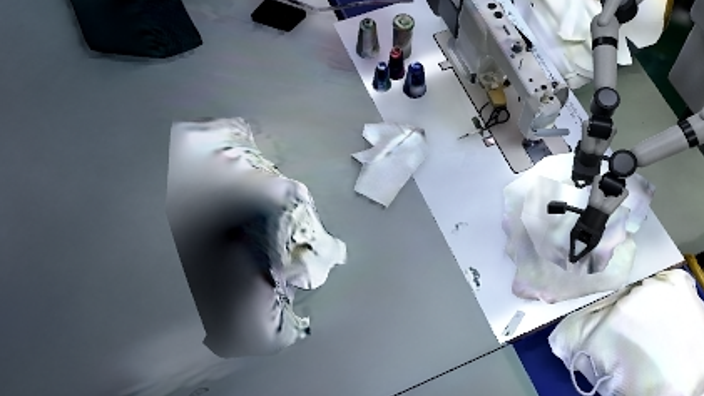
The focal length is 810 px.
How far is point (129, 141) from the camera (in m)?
2.161
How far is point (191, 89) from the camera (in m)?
2.261
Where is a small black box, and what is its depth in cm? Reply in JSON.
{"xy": [275, 12], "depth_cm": 238.5}
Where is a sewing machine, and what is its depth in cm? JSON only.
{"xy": [484, 40], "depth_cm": 219.8}
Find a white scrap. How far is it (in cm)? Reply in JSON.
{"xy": [405, 154], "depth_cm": 217.1}
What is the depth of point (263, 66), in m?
2.318
